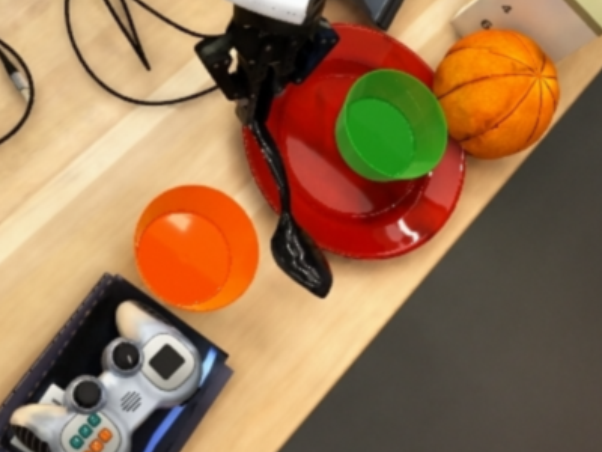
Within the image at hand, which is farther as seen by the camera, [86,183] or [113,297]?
[86,183]

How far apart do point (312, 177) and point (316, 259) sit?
148mm

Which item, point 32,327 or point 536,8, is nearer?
point 32,327

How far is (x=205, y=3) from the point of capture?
3.157ft

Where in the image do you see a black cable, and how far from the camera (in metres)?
(20, 86), 0.849 metres

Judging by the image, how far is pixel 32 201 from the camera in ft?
2.759

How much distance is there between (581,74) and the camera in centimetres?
114.3

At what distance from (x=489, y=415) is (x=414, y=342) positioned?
0.243 meters

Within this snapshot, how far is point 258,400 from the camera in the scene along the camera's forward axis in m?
0.879

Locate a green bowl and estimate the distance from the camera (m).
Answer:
[370,131], 0.995 m

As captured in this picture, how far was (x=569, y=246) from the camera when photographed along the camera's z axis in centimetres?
228.3

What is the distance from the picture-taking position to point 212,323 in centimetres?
88.0

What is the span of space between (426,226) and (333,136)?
13.7 centimetres

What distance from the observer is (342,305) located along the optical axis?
93.9 centimetres

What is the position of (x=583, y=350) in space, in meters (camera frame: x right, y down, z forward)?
(0.677, 0.299, 2.228)

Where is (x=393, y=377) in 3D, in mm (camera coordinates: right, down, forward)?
(203, 332, 2017)

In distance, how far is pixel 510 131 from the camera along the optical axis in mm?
963

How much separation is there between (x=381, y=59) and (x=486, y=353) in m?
1.256

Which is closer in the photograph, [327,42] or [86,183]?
[327,42]

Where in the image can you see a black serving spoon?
[294, 261]

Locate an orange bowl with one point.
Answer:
(209, 238)

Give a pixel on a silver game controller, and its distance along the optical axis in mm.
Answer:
(103, 409), 710 mm
